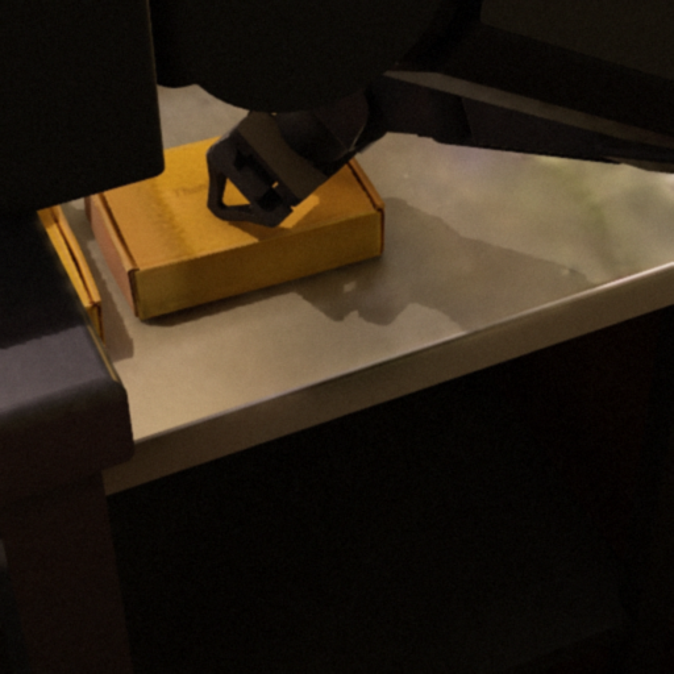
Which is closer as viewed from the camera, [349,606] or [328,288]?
[328,288]

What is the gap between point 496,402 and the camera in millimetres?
1920

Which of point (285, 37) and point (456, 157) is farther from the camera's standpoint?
point (456, 157)

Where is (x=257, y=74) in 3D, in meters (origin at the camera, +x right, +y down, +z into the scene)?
(-0.031, -0.102, 0.708)

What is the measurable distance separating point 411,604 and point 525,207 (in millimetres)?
537

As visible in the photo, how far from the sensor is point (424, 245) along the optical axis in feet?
4.281

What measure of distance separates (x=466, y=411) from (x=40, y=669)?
1.212 meters

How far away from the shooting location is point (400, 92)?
1096 millimetres

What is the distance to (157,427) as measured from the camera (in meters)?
1.184

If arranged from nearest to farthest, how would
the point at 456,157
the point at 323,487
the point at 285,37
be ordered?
1. the point at 285,37
2. the point at 456,157
3. the point at 323,487

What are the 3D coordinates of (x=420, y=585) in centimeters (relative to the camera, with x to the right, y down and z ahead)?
(8.0, 23.8, 175.1)

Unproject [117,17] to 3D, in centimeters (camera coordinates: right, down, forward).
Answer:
(-7.7, -11.3, 64.5)

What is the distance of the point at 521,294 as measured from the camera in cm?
126.8

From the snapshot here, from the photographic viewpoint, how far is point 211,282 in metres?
1.252

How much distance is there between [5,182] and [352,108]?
0.471 meters

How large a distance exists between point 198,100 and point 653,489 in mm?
521

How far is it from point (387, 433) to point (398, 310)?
0.643 m

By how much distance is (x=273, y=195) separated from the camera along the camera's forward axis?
1.204 meters

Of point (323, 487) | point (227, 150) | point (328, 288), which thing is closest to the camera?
point (227, 150)

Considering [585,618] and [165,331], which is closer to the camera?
[165,331]

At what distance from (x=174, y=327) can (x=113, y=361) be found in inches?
1.98

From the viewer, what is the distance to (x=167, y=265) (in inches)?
48.28

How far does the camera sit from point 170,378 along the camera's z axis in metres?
1.215
